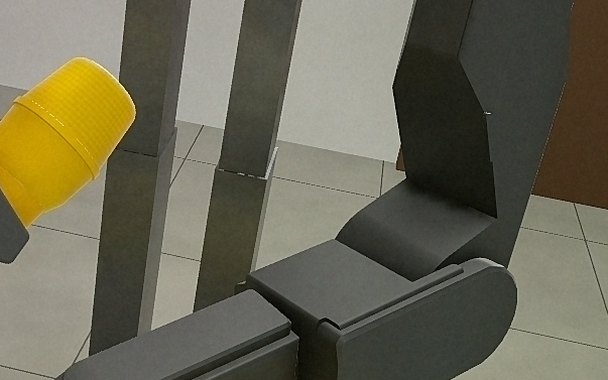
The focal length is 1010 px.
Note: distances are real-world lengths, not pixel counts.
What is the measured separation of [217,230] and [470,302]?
0.277 m

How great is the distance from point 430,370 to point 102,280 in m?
0.361

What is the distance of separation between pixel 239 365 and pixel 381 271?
0.122 m

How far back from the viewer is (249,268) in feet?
2.922

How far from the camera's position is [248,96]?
0.829 metres

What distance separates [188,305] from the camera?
232.4 centimetres

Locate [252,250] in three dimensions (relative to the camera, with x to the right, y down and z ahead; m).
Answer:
(-0.045, 0.053, 0.883)

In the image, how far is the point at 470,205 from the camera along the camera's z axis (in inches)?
28.03

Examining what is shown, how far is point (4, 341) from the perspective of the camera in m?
2.061

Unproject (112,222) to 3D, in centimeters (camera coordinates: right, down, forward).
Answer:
(-17.0, 2.8, 88.5)

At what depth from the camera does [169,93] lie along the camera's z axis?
33.82 inches

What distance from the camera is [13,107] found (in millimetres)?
406

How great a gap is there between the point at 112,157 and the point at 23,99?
0.460m

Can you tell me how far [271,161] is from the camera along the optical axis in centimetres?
89.1

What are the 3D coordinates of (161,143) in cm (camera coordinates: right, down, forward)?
(-12.3, -4.0, 86.9)

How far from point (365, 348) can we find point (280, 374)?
0.182 ft

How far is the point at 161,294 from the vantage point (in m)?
2.346
